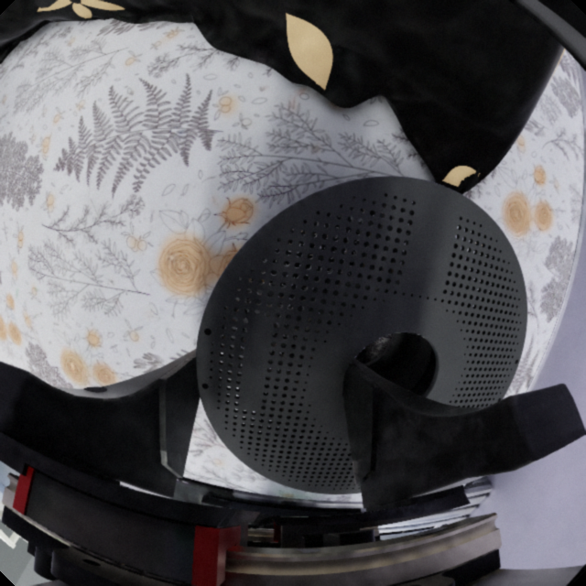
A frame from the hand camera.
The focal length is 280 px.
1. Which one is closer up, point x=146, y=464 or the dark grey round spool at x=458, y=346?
Point x=146, y=464
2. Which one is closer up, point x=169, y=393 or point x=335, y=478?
Point x=169, y=393
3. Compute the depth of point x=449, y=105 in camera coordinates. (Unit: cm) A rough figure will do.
13 cm
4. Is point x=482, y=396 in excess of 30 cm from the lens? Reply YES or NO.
NO
